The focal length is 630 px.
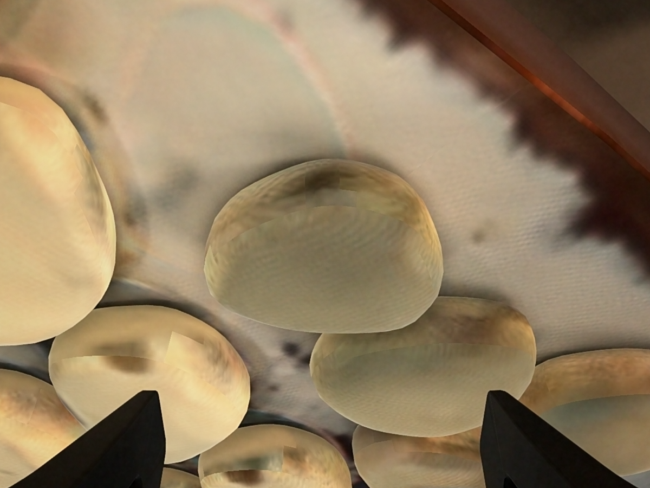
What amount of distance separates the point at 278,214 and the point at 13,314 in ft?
0.194

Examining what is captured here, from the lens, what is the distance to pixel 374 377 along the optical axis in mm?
151

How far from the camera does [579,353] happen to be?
176 millimetres

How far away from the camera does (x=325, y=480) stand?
7.93 inches

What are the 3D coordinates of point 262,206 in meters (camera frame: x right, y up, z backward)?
(-0.012, 0.007, -0.121)

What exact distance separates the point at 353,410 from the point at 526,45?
0.311 ft

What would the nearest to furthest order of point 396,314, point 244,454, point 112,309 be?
point 396,314 < point 112,309 < point 244,454

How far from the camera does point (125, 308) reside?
158 mm

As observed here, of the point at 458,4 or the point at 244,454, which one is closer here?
the point at 458,4

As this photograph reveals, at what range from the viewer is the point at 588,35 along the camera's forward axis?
3.620 ft

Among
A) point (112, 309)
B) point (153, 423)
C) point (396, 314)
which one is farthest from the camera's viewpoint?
point (112, 309)

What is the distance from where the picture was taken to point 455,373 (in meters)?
0.149

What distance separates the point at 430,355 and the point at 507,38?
0.071 m

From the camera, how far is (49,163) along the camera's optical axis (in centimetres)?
10.9

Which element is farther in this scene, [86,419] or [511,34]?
[86,419]

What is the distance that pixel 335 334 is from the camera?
158 mm

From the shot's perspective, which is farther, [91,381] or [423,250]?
[91,381]

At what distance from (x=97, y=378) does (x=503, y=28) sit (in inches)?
4.65

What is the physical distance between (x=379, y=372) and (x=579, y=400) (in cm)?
5.7

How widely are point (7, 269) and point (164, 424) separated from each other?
0.213 ft

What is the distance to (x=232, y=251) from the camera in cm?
12.2

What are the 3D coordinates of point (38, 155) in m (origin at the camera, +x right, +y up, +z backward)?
(-0.049, 0.015, -0.107)

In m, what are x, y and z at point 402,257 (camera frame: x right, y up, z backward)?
(0.015, -0.003, -0.120)
